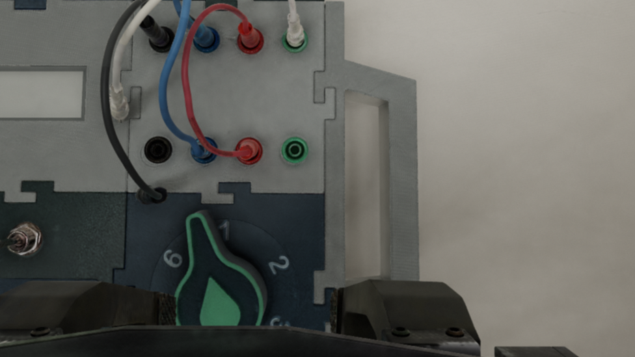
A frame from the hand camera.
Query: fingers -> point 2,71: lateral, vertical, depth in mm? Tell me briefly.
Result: Move 136 millimetres to the left, 97 millimetres up and 71 millimetres forward.
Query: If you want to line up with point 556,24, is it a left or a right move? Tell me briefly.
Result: I'd say right.
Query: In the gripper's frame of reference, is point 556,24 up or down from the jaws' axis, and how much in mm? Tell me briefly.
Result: I'd say 140 millimetres up.
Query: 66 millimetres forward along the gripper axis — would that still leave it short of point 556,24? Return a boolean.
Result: true
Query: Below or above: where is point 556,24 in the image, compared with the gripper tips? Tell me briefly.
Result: Point 556,24 appears above the gripper tips in the image.
